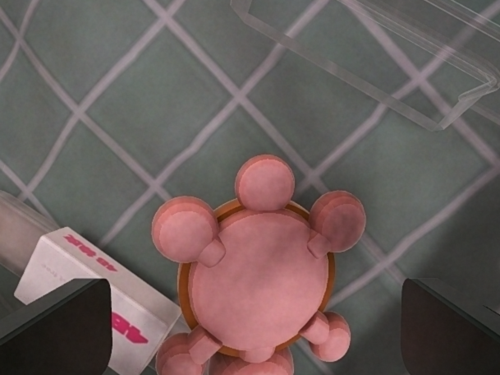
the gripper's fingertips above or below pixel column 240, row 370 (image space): above
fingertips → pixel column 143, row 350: 0.062 meters
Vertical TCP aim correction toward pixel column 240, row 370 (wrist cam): down
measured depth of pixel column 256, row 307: 0.097 meters
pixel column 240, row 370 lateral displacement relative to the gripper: 0.005 meters to the left
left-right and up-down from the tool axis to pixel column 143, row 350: 0.041 meters to the left / 0.028 meters down
